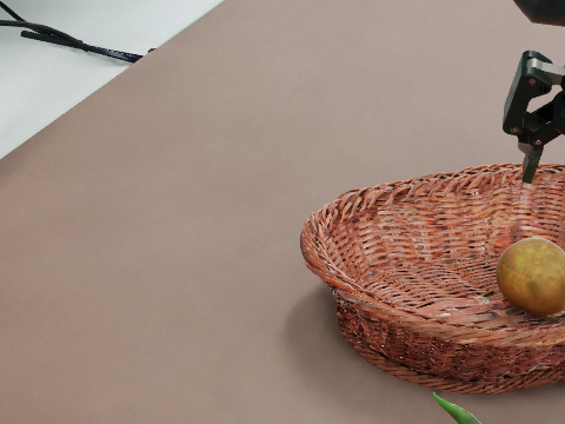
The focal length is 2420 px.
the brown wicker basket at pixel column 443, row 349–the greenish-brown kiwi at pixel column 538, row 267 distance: 13 centimeters
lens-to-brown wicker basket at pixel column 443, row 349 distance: 170 centimeters
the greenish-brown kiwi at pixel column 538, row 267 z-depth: 179 centimeters
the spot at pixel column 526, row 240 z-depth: 182 centimeters
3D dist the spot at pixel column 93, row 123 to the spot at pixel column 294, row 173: 19 centimeters
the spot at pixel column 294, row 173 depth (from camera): 203 centimeters
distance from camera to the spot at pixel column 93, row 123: 208 centimeters
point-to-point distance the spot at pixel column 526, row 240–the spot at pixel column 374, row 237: 12 centimeters
